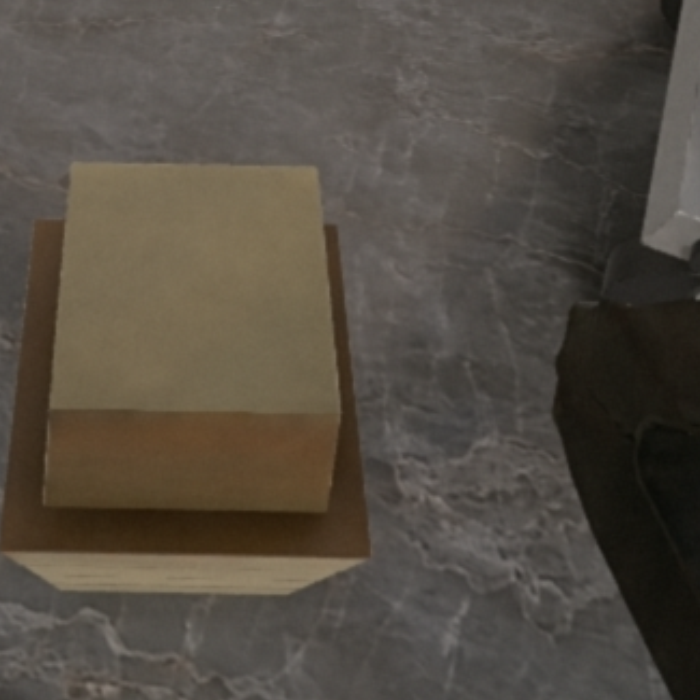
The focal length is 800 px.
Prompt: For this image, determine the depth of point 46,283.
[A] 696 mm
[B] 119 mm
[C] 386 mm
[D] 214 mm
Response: B

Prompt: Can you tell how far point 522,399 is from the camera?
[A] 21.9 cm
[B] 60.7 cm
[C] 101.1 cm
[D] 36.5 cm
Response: A

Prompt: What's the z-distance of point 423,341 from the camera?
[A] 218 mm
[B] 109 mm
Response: A

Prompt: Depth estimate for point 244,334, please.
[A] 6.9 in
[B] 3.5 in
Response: B

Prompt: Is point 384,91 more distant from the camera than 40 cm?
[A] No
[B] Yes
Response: A

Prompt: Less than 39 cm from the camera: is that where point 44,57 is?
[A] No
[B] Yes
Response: B

